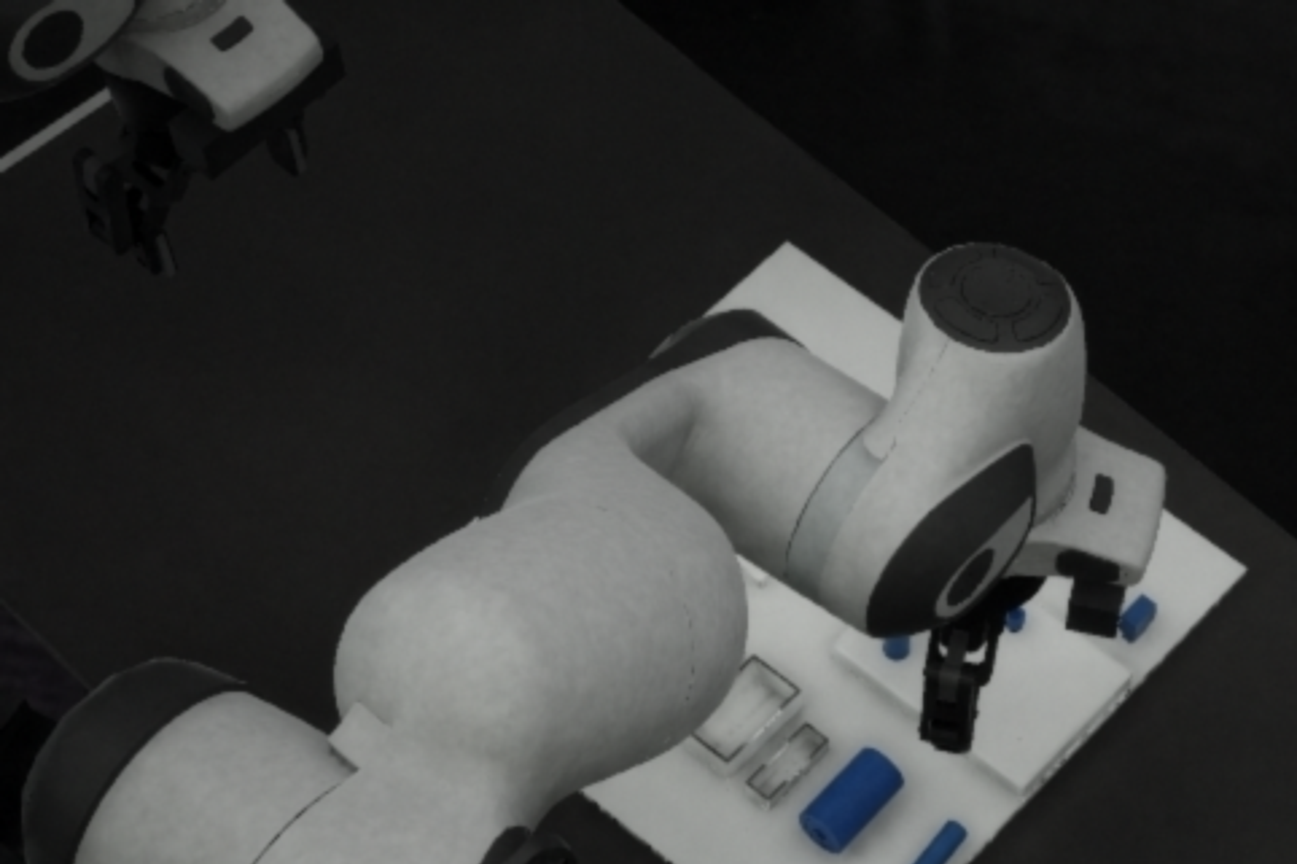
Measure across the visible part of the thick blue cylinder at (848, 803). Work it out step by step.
Physical size ≈ 6.6 cm
Edges: (812, 841), (890, 759)
Size in the image = √((890 - 812)² + (841 - 759)²) = 113 px
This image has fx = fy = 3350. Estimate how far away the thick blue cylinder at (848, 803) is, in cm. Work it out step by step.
Distance from the camera = focal length · physical size / size in the image = 3350 · 6.6 / 113 = 195.7 cm
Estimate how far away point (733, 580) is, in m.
1.302
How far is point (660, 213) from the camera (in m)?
2.219
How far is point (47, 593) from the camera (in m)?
2.046
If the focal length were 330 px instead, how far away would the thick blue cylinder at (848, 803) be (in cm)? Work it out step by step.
Distance from the camera = focal length · physical size / size in the image = 330 · 6.6 / 113 = 19.3 cm
